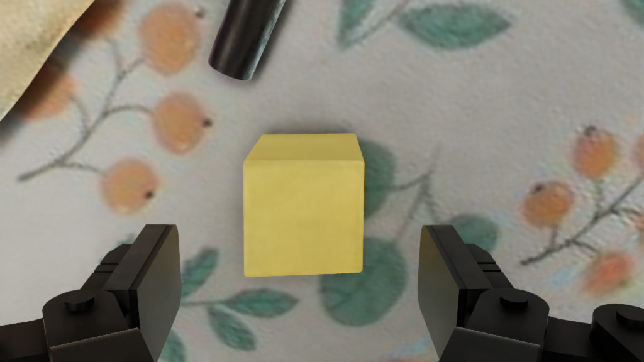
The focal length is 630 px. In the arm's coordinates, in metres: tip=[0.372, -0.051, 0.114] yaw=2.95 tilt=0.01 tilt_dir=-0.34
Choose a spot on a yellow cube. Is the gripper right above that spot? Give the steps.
Yellow cube: pixel (295, 211)
Spot straight below the gripper: (301, 224)
Offset right in the image ≈ -0.002 m
Offset up in the image ≈ 0.004 m
Image right, in the arm's axes = (cos(yaw), sin(yaw)) = (cos(2.95), sin(2.95)) = (-0.982, 0.190)
Image up, in the arm's axes = (-sin(yaw), cos(yaw)) = (-0.190, -0.982)
Move = offset right * image right + offset up * image up = -0.002 * (-0.982, 0.190) + 0.004 * (-0.190, -0.982) = (0.001, -0.004) m
Goal = tip + move = (0.372, -0.051) + (0.001, -0.004) = (0.373, -0.055) m
Distance to move = sqrt(0.001^2 + (-0.004)^2) = 0.004 m
Lined up (within 0.02 m)? 0.004 < 0.02, so yes
